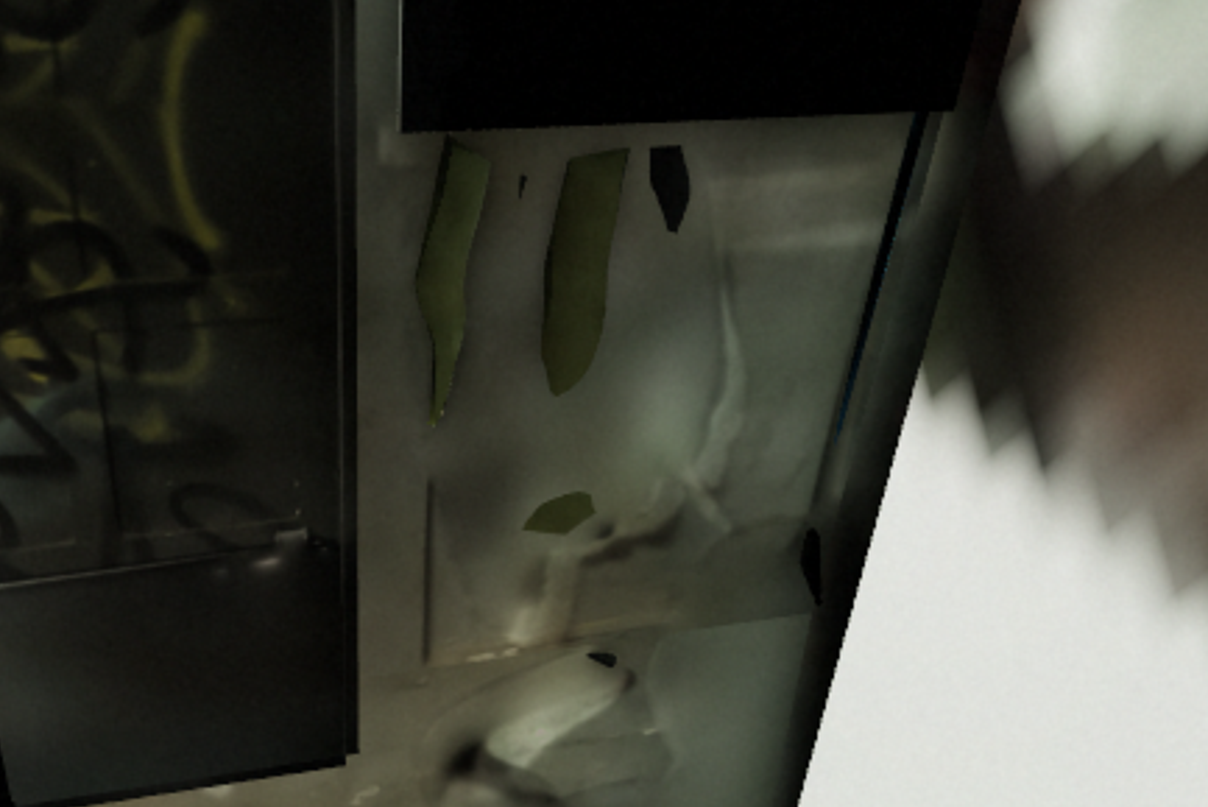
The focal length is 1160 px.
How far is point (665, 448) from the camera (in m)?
1.437
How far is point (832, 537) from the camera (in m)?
1.592
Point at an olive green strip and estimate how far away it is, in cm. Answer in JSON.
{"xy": [581, 199], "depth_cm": 121.9}
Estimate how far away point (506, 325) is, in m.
1.288
